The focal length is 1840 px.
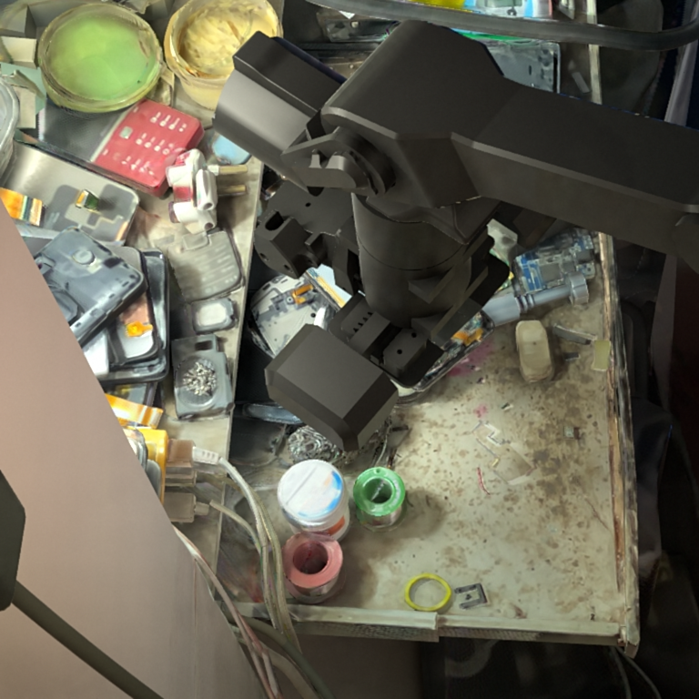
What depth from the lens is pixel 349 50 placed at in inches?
46.63

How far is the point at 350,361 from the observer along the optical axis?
0.94 m

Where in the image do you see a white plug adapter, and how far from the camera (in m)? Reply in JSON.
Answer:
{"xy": [200, 201], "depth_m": 1.067}

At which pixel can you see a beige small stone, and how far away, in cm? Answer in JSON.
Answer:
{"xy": [528, 349], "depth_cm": 108.2}

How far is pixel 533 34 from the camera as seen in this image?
1148 millimetres

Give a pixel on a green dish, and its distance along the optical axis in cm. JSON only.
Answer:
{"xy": [115, 71], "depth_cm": 112.5}

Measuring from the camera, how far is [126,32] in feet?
3.73

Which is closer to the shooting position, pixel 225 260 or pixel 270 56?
pixel 270 56

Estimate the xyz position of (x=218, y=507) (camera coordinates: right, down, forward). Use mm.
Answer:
(-71, 86, 1006)

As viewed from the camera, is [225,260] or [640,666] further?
[640,666]

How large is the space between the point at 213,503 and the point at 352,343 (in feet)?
0.42

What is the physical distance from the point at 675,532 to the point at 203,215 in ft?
2.16

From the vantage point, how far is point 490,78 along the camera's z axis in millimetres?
779

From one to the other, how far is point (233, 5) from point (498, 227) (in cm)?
21.7

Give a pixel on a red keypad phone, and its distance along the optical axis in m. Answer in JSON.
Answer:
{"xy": [144, 152], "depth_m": 1.106}

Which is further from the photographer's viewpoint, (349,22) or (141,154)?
(349,22)

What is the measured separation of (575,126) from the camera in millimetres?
741

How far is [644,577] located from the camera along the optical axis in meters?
1.41

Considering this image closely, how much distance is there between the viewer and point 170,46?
44.08 inches

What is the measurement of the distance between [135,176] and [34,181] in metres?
0.06

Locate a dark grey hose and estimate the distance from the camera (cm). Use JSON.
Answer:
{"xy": [575, 33], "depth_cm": 115.6}

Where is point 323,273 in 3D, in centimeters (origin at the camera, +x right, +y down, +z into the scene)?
(-1.5, -4.5, 109.5)
